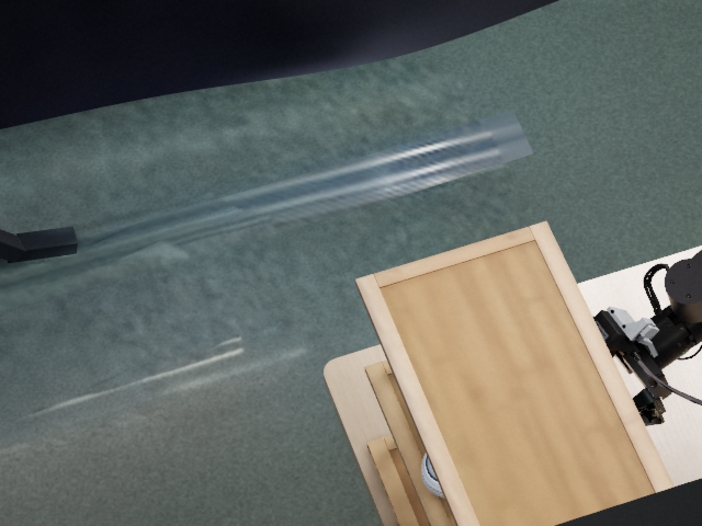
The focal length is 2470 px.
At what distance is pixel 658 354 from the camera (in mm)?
2861

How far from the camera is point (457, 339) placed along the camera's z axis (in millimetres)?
2748

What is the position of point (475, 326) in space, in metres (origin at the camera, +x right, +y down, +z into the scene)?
(0.139, 0.071, 2.757)

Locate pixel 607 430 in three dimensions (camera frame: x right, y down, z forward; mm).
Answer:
(278, 181, 2672)

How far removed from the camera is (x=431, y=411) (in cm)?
269.4

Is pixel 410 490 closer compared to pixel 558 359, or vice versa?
pixel 558 359

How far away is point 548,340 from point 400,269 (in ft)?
0.628

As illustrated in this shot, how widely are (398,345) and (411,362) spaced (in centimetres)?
2.5

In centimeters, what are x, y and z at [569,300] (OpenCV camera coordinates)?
(24.6, 4.2, 276.7)

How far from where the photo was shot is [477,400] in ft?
8.862

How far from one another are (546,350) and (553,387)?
0.049 meters

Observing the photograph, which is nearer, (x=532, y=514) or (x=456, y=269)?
(x=532, y=514)

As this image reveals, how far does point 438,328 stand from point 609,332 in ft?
0.663

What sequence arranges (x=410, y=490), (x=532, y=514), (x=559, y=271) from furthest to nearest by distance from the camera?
(x=410, y=490)
(x=559, y=271)
(x=532, y=514)

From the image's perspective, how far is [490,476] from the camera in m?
2.647

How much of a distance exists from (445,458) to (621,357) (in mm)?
345

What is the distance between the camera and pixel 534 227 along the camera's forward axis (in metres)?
2.827

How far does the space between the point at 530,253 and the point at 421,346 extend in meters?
0.176

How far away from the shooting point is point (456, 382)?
106.90 inches

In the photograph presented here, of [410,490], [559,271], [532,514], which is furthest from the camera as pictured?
[410,490]

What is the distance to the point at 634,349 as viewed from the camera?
280.4cm

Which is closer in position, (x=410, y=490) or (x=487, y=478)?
(x=487, y=478)

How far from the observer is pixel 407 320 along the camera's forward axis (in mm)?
2765
